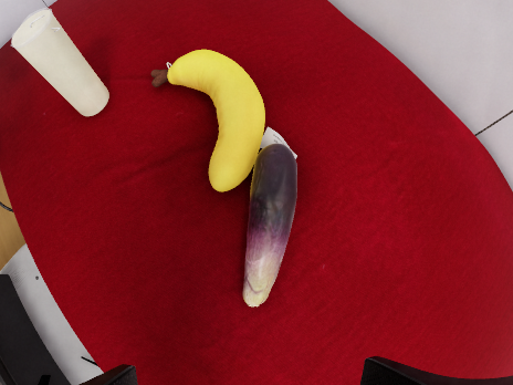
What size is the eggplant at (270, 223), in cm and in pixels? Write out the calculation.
Actual size ≈ 14.5 cm
Edge pixels: (265, 300), (277, 142)
Apparent size = √((277 - 265)² + (300 - 142)²) = 158 px
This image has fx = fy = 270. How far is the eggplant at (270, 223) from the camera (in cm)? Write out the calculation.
Depth = focal length · actual size / apparent size = 270 · 14.5 / 158 = 24.8 cm
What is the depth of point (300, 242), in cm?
26.3
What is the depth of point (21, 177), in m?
0.292
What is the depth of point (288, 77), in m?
0.304
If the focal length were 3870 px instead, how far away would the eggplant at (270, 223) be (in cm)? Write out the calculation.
Depth = focal length · actual size / apparent size = 3870 · 14.5 / 158 = 355.2 cm
